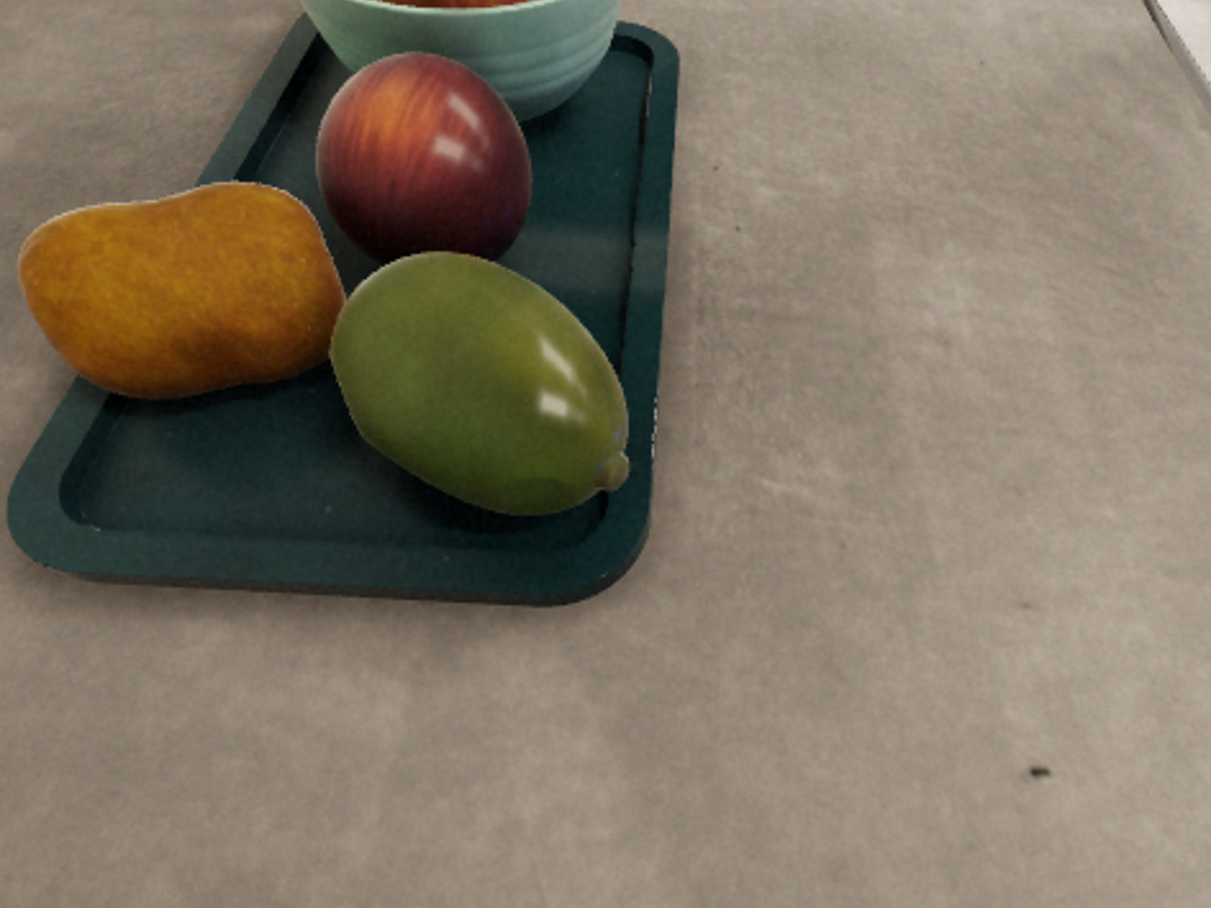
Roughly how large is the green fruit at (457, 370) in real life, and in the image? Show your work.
Actual size ≈ 7.7 cm
Opposite edges: (341, 312), (622, 453)
Apparent size = √((622 − 341)² + (453 − 312)²) = 314 px
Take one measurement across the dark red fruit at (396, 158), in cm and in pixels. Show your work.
Actual size ≈ 5.9 cm
Opposite edges: (315, 162), (528, 153)
Apparent size = √((528 − 315)² + (162 − 153)²) = 213 px
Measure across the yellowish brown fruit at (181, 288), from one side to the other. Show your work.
Actual size ≈ 4.9 cm
Opposite edges: (165, 198), (201, 392)
Apparent size = √((201 − 165)² + (392 − 198)²) = 197 px
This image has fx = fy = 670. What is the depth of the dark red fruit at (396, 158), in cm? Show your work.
Depth = focal length × actual size / apparent size = 670 × 5.9 / 213 = 18.6 cm
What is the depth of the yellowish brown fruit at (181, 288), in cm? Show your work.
Depth = focal length × actual size / apparent size = 670 × 4.9 / 197 = 16.7 cm
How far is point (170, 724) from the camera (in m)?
0.156
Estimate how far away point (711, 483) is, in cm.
20.0
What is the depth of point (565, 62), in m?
0.232
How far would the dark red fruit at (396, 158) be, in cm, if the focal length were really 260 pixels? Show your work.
Depth = focal length × actual size / apparent size = 260 × 5.9 / 213 = 7.2 cm
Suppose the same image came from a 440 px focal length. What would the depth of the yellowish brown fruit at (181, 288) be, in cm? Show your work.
Depth = focal length × actual size / apparent size = 440 × 4.9 / 197 = 10.9 cm
